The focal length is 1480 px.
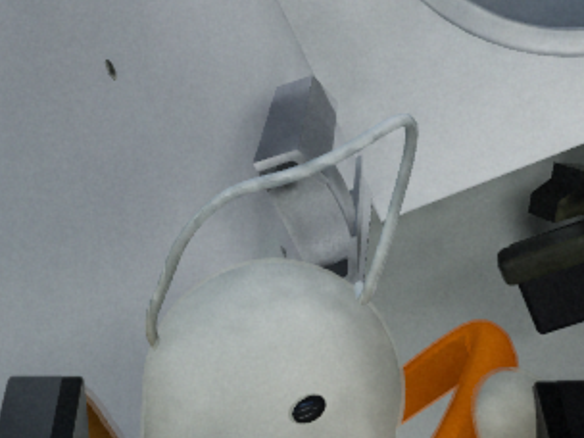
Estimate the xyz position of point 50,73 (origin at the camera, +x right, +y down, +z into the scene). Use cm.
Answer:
(-5.2, -3.1, 31.8)

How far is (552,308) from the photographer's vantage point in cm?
102.5

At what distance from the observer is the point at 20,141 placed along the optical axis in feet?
0.950

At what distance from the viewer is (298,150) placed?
1.440 feet

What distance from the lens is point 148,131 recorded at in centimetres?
36.4

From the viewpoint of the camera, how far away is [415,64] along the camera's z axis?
568 mm

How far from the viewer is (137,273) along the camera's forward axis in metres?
0.321

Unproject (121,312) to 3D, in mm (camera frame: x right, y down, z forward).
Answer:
(-35, 19, 305)

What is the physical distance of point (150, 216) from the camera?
0.343 metres

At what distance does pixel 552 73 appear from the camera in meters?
0.564

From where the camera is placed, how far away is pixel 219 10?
0.474m
